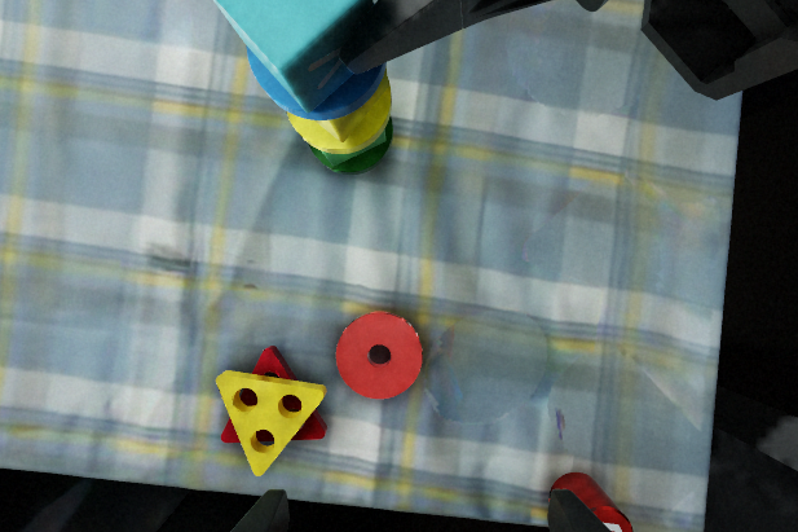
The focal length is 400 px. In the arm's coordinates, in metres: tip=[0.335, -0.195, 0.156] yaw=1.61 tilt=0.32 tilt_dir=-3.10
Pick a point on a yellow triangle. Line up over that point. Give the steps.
Yellow triangle: at (247, 421)
Where the gripper would land: (411, 374)
Offset right in the image ≈ -0.080 m
Offset up in the image ≈ -0.020 m
Image right, in the arm's axes = (cos(yaw), sin(yaw)) = (cos(1.61), sin(1.61)) = (-0.039, 0.999)
Image up, in the arm's axes = (-sin(yaw), cos(yaw)) = (-0.999, -0.039)
Move = offset right × image right + offset up × image up = -0.080 × (-0.039, 0.999) + (-0.020) × (-0.999, -0.039) = (0.023, -0.079) m
Goal = tip + move = (0.335, -0.195) + (0.023, -0.079) = (0.358, -0.274) m
Distance to move = √(0.023² + (-0.079)²) = 0.082 m
Lined up to begin with (within 0.02 m)? 0.082 ≥ 0.02, so no
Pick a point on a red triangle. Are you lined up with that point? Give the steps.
Red triangle: at (281, 369)
Where the gripper would land: (411, 374)
Offset right in the image ≈ -0.066 m
Offset up in the image ≈ 0.003 m
Image right, in the arm's axes = (cos(yaw), sin(yaw)) = (cos(1.61), sin(1.61)) = (-0.039, 0.999)
Image up, in the arm's axes = (-sin(yaw), cos(yaw)) = (-0.999, -0.039)
Move = offset right × image right + offset up × image up = -0.066 × (-0.039, 0.999) + 0.003 × (-0.999, -0.039) = (0.000, -0.066) m
Goal = tip + move = (0.335, -0.195) + (0.000, -0.066) = (0.335, -0.261) m
Distance to move = √(0.000² + (-0.066)²) = 0.066 m
Lined up (within 0.02 m)? 0.066 ≥ 0.02, so no
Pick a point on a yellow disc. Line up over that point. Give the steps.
Yellow disc: at (382, 108)
Where the gripper would land: (411, 374)
Offset right in the image ≈ -0.012 m
Offset up in the image ≈ 0.121 m
Image right, in the arm's axes = (cos(yaw), sin(yaw)) = (cos(1.61), sin(1.61)) = (-0.039, 0.999)
Image up, in the arm's axes = (-sin(yaw), cos(yaw)) = (-0.999, -0.039)
Move = offset right × image right + offset up × image up = -0.012 × (-0.039, 0.999) + 0.121 × (-0.999, -0.039) = (-0.120, -0.017) m
Goal = tip + move = (0.335, -0.195) + (-0.120, -0.017) = (0.215, -0.212) m
Distance to move = √((-0.120)² + (-0.017)²) = 0.121 m
Lined up to begin with (within 0.02 m)? 0.121 ≥ 0.02, so no
